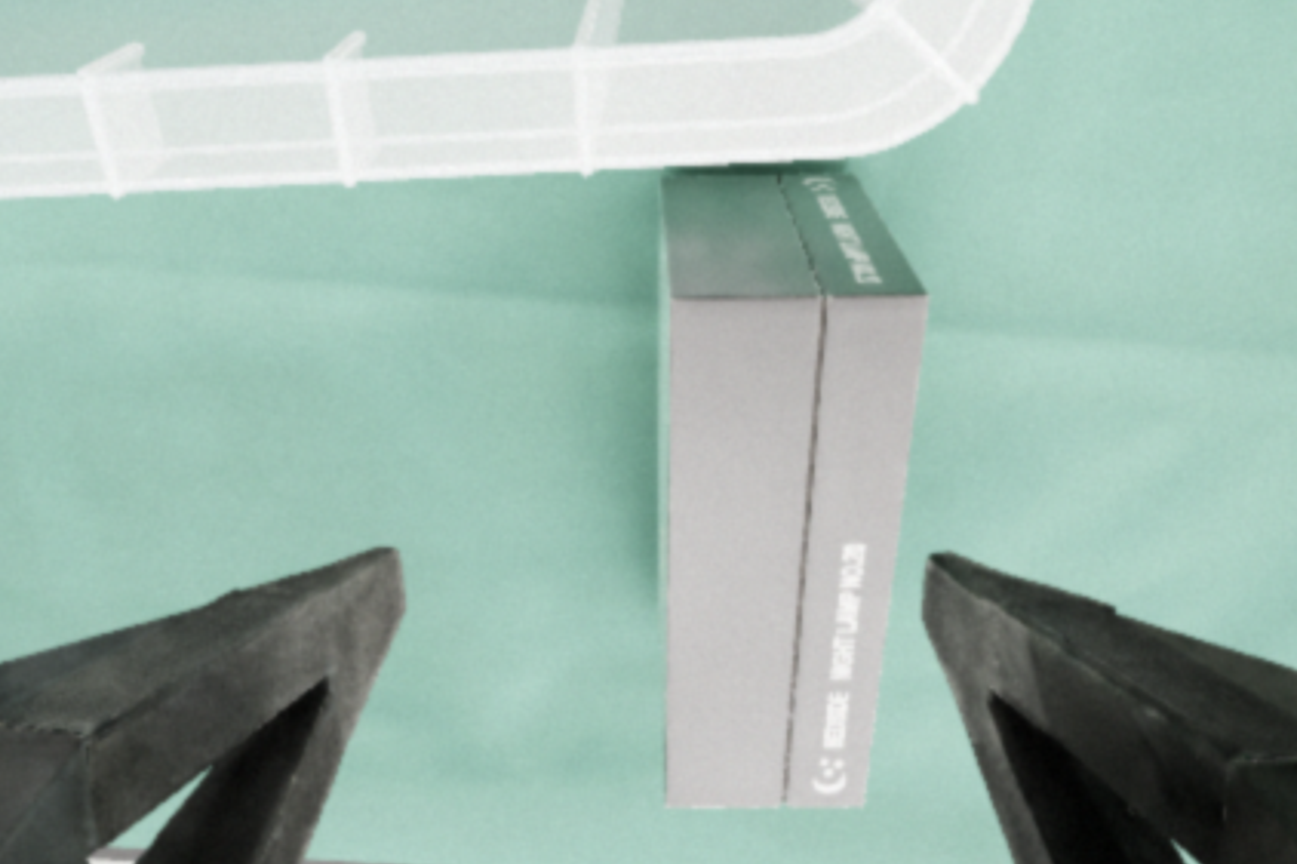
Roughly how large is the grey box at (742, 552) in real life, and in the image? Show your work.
Real span ≈ 16.0 cm
Edge pixels: (742, 176), (742, 808)
Span in pixels = 808 − 176 = 632 px
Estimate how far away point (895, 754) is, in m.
0.413
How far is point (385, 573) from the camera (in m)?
0.160
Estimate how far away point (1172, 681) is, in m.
0.106
